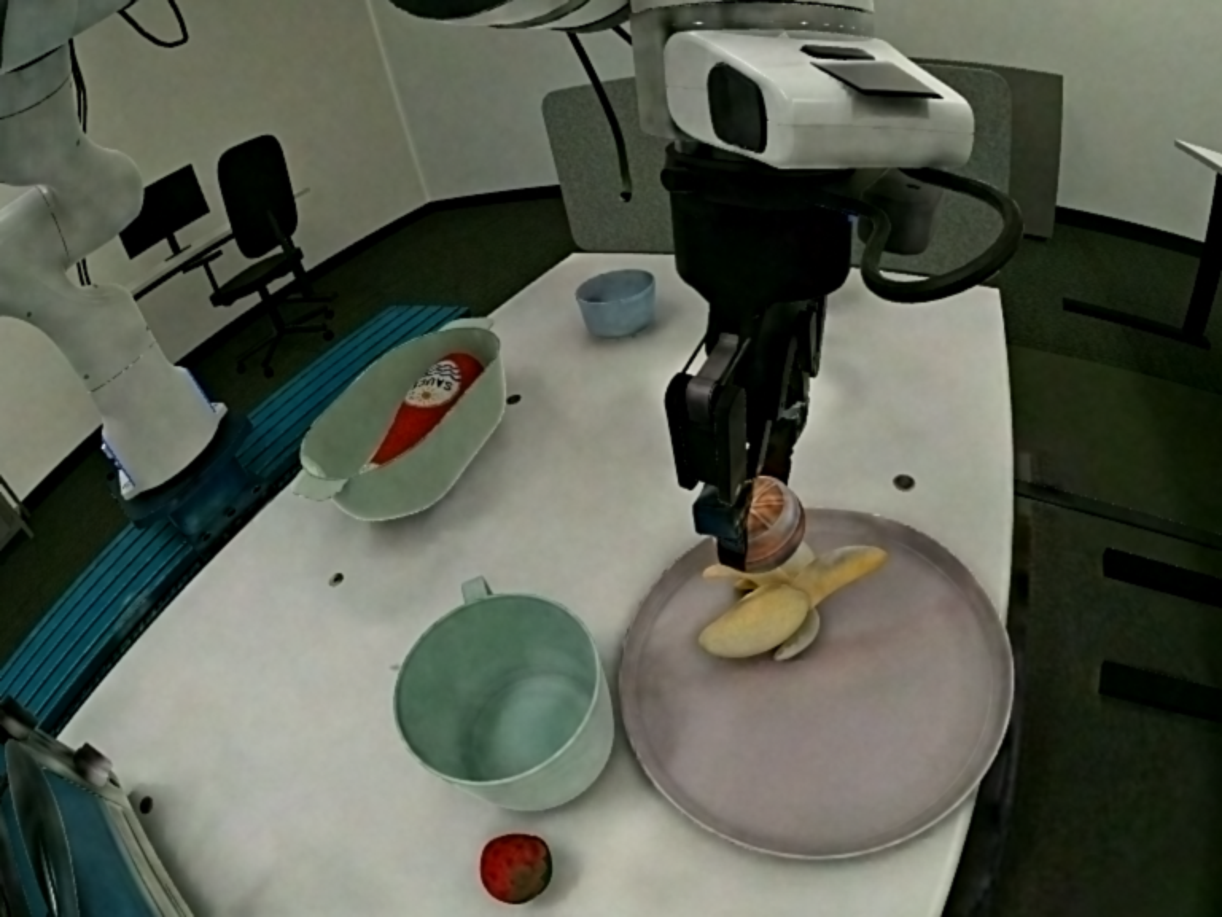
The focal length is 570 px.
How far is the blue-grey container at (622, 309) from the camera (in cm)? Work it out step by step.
Real size ≈ 10.2 cm
Edge pixels: (582, 315), (655, 291)
Size in the image = √((655 - 582)² + (315 - 291)²) = 77 px
Distance = focal length · real size / size in the image = 570 · 10.2 / 77 = 75.5 cm
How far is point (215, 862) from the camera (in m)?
0.285
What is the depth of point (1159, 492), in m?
0.959
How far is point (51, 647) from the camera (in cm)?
48.7
